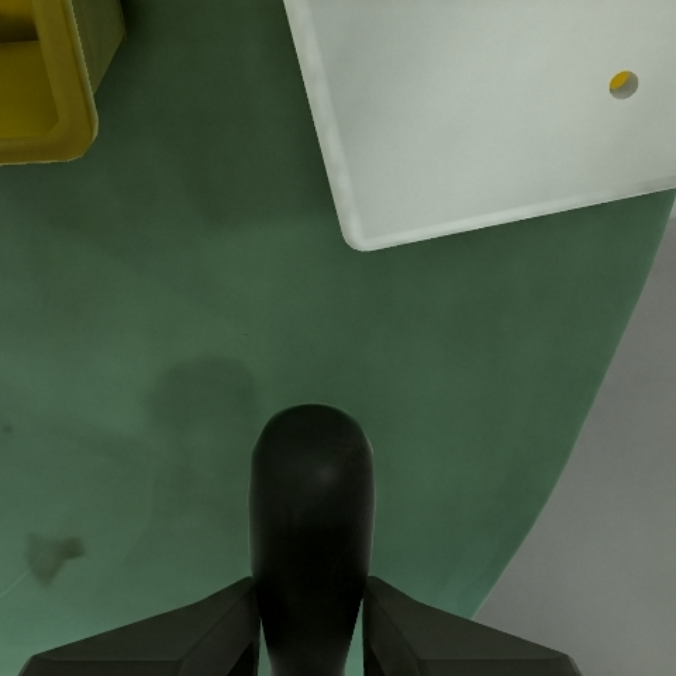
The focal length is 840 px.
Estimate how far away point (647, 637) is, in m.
0.582
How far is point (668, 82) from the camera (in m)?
0.103
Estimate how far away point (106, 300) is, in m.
0.183
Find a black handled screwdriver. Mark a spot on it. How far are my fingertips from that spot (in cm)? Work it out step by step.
Where the fingertips would meet: at (311, 605), depth ≈ 17.3 cm
Black handled screwdriver: at (320, 597), depth ≈ 14.7 cm
Forward = object depth - fingertip depth = 14.7 - 17.3 = -2.6 cm
Right of the fingertips ≈ 0.2 cm
Down from the fingertips ≈ -1.0 cm
Straight-line distance = √(forward² + right² + down²) = √((-2.6)² + 0.2² + (-1.0)²) = 2.8 cm
